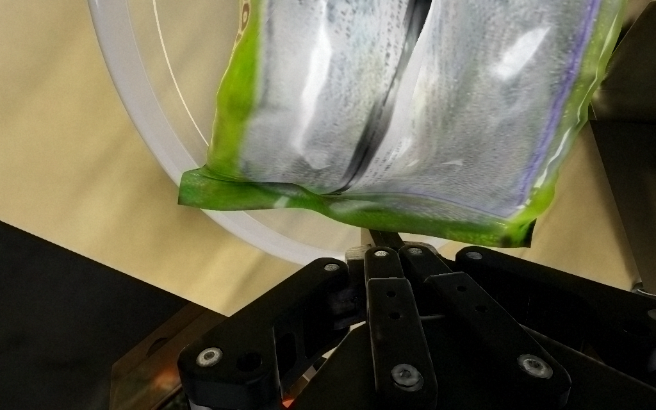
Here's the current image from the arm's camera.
- left or right from the gripper to point [550, 259]: Right.
- fingertip advance needed to reach point [655, 191]: 8.1cm.
- fingertips → point [602, 225]: 28.3cm.
- TCP to point [550, 259] along tool axis: 10.5cm.
- EE-frame vertical error point [550, 259]: Down: 7.8cm.
- lateral correction for point [655, 191]: Right: 22.4cm.
